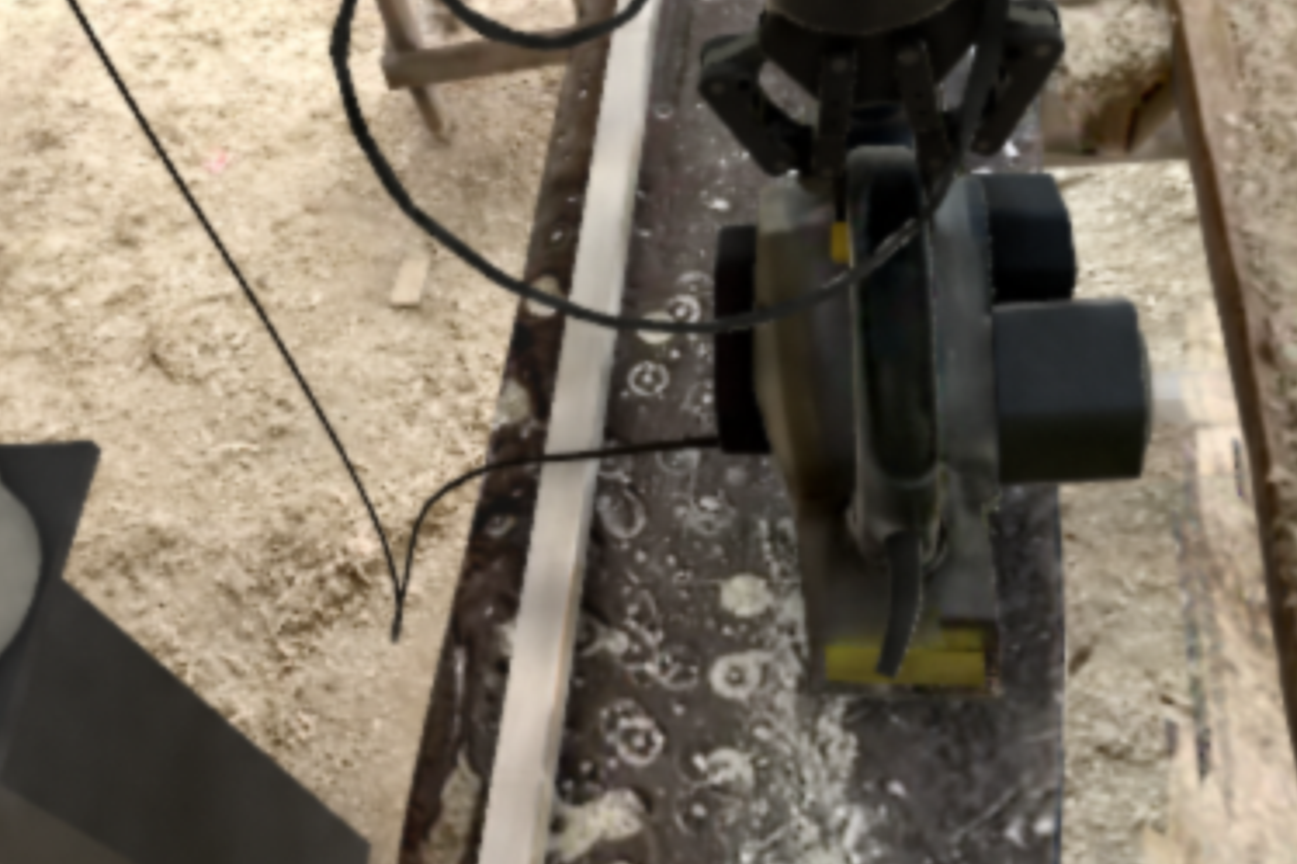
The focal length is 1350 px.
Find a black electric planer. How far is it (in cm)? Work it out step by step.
Position in the image: (924, 376)
Opposite edges: (791, 509), (1150, 377)
Span in the image = √((1150 - 791)² + (509 - 377)²) = 382 px
Real span ≈ 15.8 cm
Distance from the camera = focal length · real span / span in the image = 1350 · 15.8 / 382 = 55.8 cm
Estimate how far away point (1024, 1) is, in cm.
50.6
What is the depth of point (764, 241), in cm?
61.2
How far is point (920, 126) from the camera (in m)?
0.522
